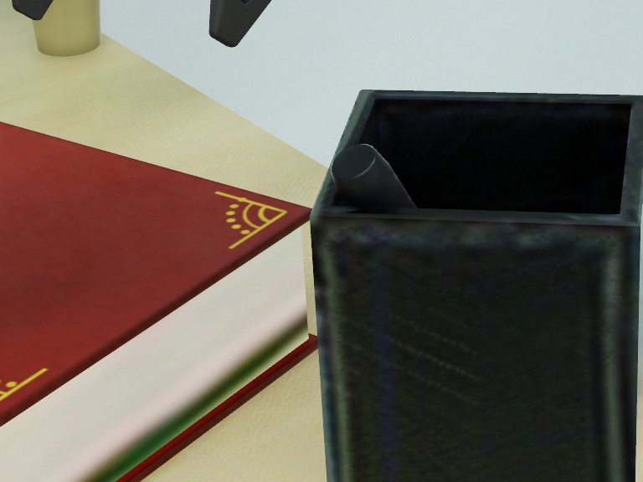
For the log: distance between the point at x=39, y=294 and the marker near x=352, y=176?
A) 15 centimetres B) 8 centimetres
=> A
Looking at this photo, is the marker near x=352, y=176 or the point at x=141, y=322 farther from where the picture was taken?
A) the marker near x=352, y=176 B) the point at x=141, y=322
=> B
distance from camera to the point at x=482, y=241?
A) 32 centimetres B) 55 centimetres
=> B
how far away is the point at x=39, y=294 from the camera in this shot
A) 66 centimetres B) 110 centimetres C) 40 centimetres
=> A
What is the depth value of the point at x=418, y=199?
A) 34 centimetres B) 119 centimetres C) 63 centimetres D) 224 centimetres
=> C
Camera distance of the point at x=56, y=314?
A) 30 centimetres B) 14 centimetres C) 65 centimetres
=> C
